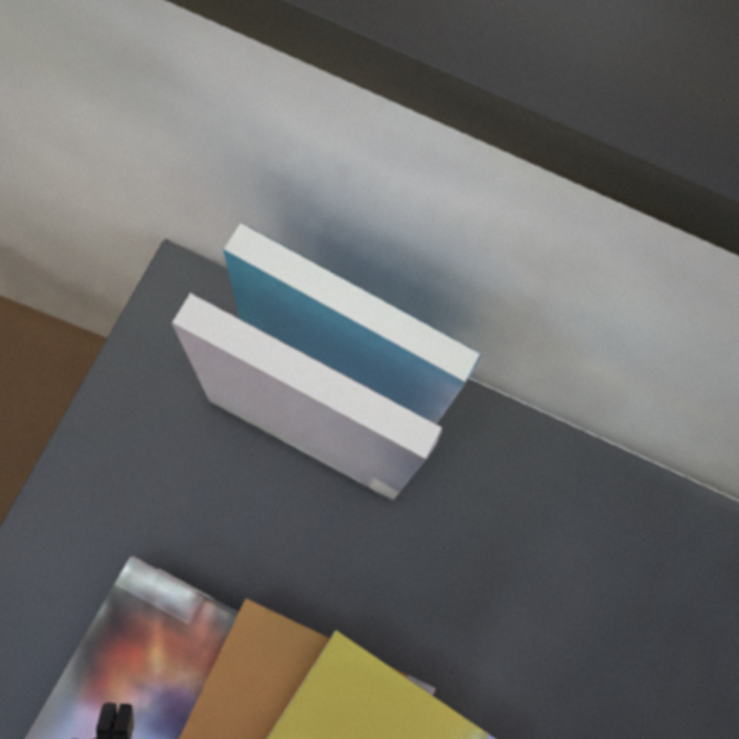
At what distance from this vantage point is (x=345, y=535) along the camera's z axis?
765 millimetres

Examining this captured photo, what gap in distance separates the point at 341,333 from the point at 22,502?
0.322 m

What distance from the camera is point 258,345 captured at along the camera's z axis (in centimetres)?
56.5

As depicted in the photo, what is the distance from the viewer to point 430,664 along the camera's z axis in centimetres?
74.5

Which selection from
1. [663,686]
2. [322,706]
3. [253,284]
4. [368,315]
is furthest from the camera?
[663,686]

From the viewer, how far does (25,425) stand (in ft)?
3.379

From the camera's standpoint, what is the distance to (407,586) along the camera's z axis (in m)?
0.758

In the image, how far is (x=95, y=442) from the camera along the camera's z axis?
0.770 meters

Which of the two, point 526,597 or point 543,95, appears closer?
point 543,95

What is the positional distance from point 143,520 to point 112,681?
0.419 ft

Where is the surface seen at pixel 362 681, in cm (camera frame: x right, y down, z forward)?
(-0.5, 21.5, 66.3)

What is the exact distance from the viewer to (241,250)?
574mm

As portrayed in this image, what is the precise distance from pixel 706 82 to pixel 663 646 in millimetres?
506

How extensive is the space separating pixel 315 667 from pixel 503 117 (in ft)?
1.370

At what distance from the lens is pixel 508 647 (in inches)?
29.61

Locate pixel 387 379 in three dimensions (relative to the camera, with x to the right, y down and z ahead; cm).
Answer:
(1.2, 0.7, 65.0)

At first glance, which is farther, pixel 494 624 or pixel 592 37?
pixel 494 624

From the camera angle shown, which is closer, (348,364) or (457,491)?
(348,364)

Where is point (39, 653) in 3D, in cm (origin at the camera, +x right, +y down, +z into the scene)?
(-25.1, 21.6, 72.9)

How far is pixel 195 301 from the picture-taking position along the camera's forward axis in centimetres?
56.9

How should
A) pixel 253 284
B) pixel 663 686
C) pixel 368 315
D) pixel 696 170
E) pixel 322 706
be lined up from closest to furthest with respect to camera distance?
pixel 696 170 < pixel 368 315 < pixel 253 284 < pixel 322 706 < pixel 663 686

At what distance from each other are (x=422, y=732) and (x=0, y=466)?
577 mm

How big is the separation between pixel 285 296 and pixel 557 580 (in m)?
0.340
